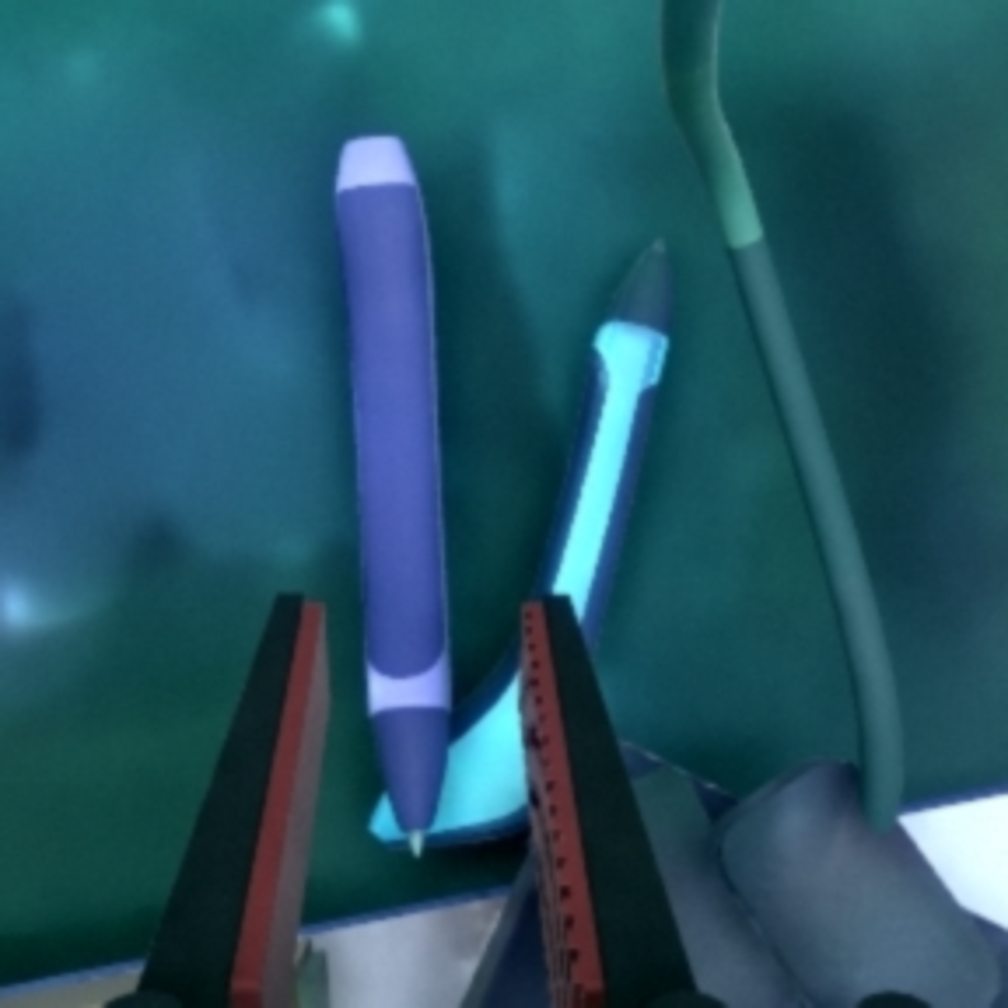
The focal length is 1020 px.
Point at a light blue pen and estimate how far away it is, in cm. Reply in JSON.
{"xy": [628, 320], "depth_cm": 27.3}
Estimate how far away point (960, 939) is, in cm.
20.0
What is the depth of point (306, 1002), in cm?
19.5
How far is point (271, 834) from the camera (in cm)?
12.2
